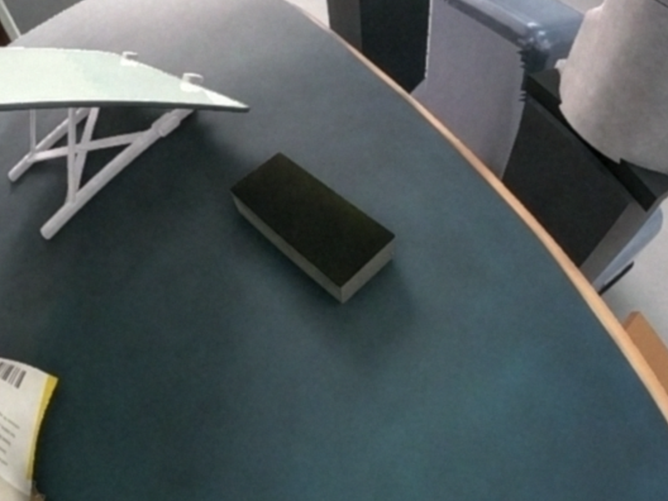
In camera coordinates, the white board at pixel <15, 85> has a depth of 18 centimetres.
As far as I can tell, the white folding stand at pixel <144, 142> is 34 centimetres from the camera.
As far as I can tell, the black block at pixel <319, 244> is 24 centimetres from the camera.
